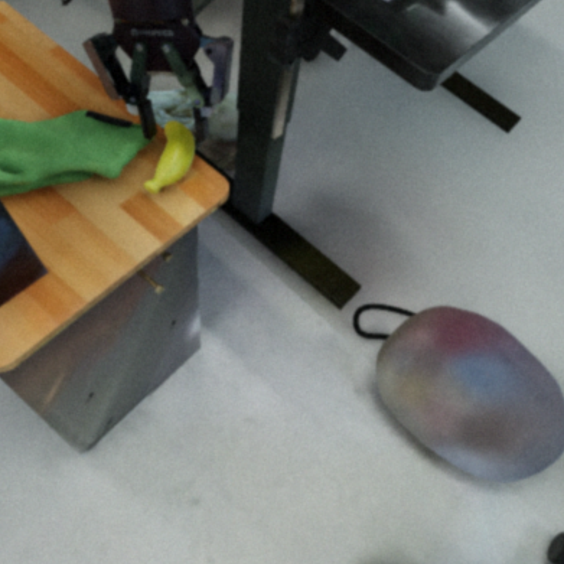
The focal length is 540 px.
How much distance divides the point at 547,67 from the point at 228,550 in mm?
1694

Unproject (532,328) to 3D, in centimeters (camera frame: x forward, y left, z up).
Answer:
(122.8, -59.5, -11.0)

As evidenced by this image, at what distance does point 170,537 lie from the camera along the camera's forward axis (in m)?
0.970

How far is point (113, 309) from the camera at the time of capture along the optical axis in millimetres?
701

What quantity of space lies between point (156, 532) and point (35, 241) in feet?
2.035

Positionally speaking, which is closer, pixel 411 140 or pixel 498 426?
pixel 498 426

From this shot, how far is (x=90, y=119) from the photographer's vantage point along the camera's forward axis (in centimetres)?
62.2

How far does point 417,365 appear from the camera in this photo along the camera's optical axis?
1.009m

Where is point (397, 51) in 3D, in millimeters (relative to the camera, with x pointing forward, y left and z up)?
(553, -124, 247)

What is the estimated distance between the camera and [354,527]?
3.286ft

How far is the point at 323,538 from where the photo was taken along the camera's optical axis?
98.9 centimetres

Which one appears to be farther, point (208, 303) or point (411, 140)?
point (411, 140)

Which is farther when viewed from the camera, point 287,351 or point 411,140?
point 411,140

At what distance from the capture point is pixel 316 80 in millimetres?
1516

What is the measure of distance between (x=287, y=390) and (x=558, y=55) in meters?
1.510

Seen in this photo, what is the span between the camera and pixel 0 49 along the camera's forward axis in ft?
2.176

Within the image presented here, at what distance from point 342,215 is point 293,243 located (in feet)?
0.554
